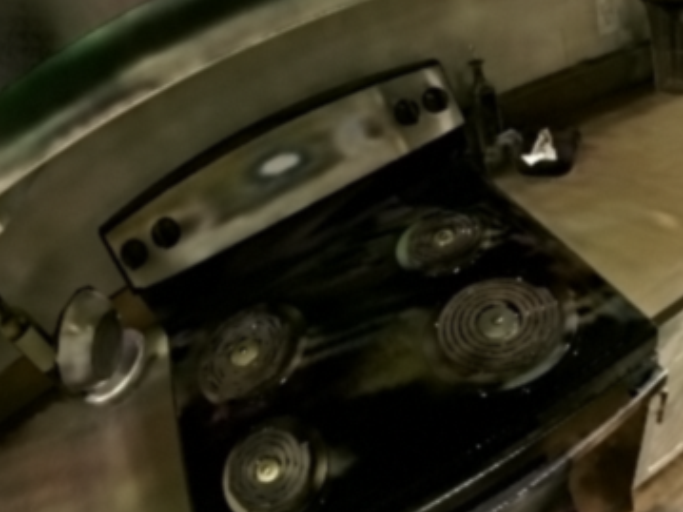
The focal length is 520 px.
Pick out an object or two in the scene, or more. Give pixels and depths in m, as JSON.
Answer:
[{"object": "round metal kitchenware", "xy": [80, 343], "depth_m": 0.909}, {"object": "oven door", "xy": [564, 455], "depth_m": 0.627}]

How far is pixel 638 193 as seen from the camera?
2.816 ft

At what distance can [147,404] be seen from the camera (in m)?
0.951

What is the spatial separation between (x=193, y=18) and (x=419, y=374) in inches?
22.72

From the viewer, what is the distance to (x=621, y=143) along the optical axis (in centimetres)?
98.9

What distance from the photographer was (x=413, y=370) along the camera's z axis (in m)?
0.774

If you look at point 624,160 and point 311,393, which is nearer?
point 311,393

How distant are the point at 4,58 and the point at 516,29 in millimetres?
979

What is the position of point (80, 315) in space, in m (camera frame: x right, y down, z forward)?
(-0.516, 0.104, 0.927)

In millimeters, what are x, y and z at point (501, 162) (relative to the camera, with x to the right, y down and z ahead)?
(341, -206, 1069)

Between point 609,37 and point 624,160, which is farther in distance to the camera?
point 609,37

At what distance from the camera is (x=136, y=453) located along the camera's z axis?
2.850 feet

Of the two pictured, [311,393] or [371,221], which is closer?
[311,393]

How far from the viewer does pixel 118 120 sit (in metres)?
0.909

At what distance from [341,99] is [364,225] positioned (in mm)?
266

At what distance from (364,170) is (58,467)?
2.886 feet

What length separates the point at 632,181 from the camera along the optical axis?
0.887m

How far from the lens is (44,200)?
36.86 inches
